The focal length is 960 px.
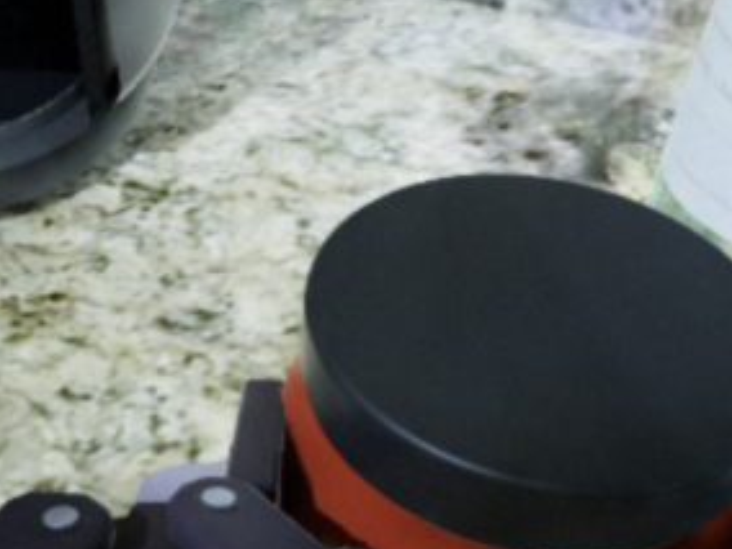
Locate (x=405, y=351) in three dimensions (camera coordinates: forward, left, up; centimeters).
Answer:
(12.6, -0.5, -1.0)

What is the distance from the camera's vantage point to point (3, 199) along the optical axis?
0.334 m

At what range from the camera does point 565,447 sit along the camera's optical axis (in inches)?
4.55

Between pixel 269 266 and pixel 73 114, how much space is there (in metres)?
0.096

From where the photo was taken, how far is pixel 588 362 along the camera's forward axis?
12.7cm

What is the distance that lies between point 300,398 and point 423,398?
2.9cm

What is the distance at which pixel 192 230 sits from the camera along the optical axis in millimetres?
345

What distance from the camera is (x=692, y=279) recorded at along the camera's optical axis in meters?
0.143

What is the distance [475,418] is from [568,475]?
13mm

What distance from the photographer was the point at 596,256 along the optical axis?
0.476ft

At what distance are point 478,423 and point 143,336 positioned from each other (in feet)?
0.670

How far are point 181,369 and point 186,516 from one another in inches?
7.33

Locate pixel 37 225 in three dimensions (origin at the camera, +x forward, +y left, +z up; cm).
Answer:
(34.1, 11.9, 1.8)

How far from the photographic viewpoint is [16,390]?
28.2 centimetres

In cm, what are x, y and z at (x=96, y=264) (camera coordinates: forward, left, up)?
(32.7, 9.3, 0.4)

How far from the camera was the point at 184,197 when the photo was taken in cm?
35.9

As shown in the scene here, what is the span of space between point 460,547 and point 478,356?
24mm

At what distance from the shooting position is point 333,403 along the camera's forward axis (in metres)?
0.124
